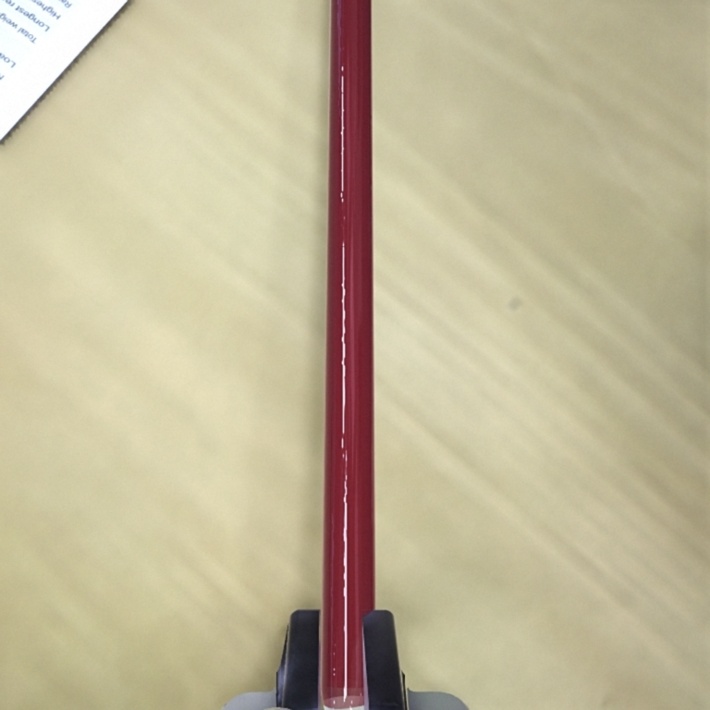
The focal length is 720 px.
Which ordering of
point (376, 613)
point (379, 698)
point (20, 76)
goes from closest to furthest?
point (379, 698), point (376, 613), point (20, 76)

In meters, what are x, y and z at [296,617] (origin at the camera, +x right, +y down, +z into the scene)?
(-0.013, 0.058, 0.158)

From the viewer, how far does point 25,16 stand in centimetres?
21.7

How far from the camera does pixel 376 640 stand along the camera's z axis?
0.149 meters

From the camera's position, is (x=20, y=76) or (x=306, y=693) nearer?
(x=306, y=693)

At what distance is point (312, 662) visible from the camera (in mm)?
142

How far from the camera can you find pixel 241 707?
5.23 inches

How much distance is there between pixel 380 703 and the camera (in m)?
0.130

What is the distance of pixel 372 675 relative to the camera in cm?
13.8

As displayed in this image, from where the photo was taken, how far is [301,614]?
6.25 inches

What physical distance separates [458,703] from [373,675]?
1.6cm

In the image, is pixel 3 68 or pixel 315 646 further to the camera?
pixel 3 68

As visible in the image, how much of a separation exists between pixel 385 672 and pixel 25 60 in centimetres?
19.6

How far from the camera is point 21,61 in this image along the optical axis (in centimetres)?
21.4

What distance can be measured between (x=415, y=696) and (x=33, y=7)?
0.218m

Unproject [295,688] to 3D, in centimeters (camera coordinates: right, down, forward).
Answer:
(-1.1, 6.2, 13.4)
